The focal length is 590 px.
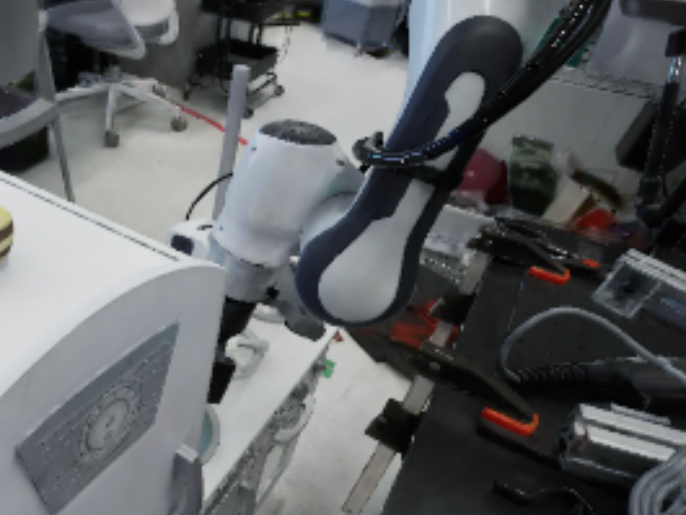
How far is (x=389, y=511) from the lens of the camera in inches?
17.51

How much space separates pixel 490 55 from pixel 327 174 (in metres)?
0.17

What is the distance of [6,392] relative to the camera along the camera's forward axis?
0.23 meters

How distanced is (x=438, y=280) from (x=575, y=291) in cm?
106.6

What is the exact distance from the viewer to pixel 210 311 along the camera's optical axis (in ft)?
1.35

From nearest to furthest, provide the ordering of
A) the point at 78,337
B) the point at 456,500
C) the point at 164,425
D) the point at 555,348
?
the point at 78,337 → the point at 164,425 → the point at 456,500 → the point at 555,348

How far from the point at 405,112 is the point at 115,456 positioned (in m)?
0.33

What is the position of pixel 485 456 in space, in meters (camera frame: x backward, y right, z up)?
(-0.519, 0.103, -0.164)

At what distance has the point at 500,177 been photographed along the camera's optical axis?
6.510 ft

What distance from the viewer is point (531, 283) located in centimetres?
74.9

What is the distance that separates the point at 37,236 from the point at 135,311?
148 millimetres

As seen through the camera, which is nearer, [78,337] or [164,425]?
[78,337]

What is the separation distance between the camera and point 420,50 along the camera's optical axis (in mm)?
494

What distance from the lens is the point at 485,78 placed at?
48.0cm

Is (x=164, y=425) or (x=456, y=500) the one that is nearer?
(x=164, y=425)

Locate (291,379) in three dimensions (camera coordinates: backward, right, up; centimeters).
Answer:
(-89.0, -8.8, -18.7)

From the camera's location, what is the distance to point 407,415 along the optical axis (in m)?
0.58

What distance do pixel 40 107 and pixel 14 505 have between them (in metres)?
1.49

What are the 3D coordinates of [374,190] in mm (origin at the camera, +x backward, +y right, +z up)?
(-496, 14, 49)

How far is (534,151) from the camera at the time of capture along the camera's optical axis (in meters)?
1.88

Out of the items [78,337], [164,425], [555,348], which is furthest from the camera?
[555,348]
